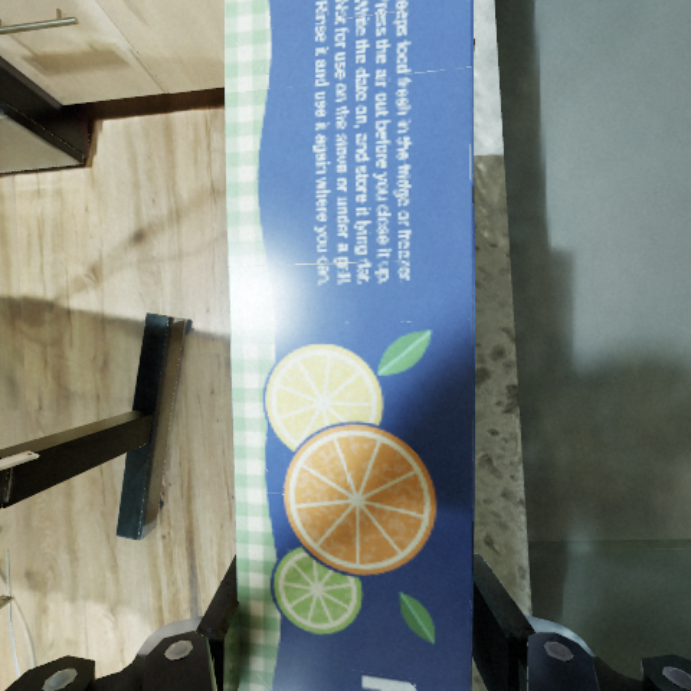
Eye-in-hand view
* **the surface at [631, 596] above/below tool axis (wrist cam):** down 9.6 centimetres
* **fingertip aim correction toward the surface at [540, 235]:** right 16.7 centimetres, up 18.0 centimetres
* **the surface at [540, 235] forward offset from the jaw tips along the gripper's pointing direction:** 19.2 centimetres
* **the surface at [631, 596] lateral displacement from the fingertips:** right 19.9 centimetres
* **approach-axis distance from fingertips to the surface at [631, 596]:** 14.4 centimetres
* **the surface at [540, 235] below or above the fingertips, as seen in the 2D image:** above
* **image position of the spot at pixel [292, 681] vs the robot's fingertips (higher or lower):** lower
